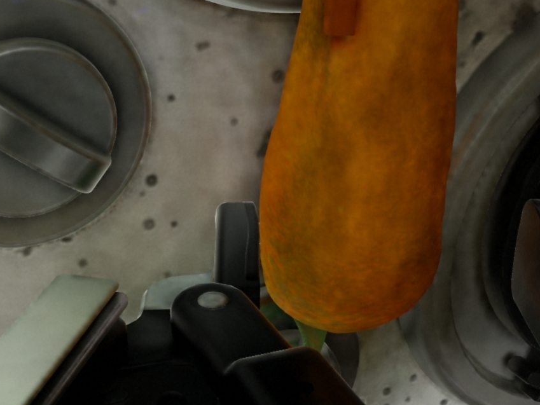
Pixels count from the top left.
Report the depth value at the toy carrot near (355, 84). [centimetres]
Roughly 14.9 cm.
From where this photo was taken, how far away is the hob knob near (45, 128)? [centimetres]
Roughly 14.8 cm.
Which of the point at (240, 334) or the point at (390, 67) is the shorter distance from the camera?
The point at (240, 334).
Give me the range from the camera to the point at (443, 285). [centimetres]
Roughly 22.1 cm.
